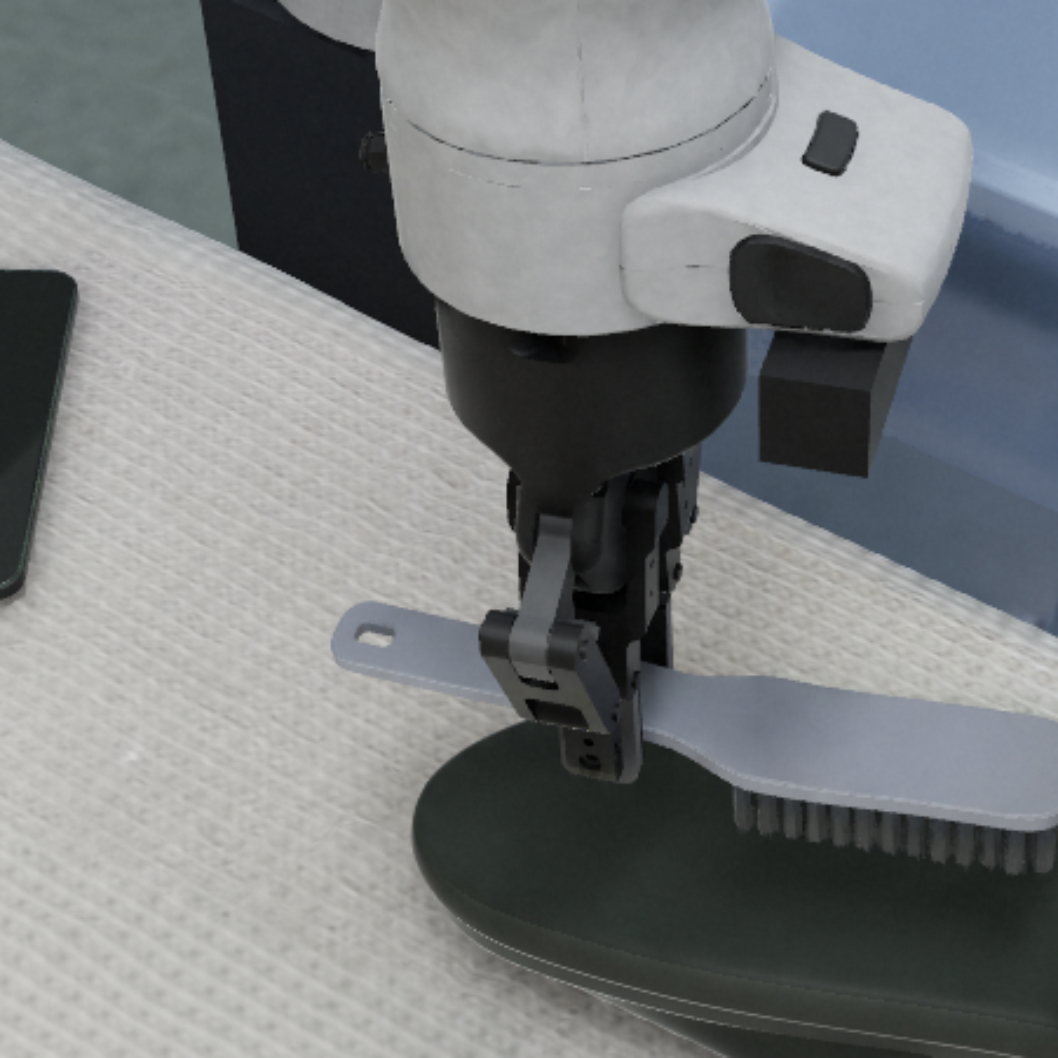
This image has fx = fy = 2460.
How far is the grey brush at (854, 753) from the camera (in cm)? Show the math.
True span ≈ 4.3 cm
Opposite edges: (841, 844), (864, 692)
Span in pixels = √((864 − 841)² + (844 − 692)²) = 154 px
Depth = focal length × true span / span in pixels = 2460 × 4.3 / 154 = 68.7 cm
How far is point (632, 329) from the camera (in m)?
0.546
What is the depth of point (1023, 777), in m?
0.663
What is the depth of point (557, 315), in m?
0.542
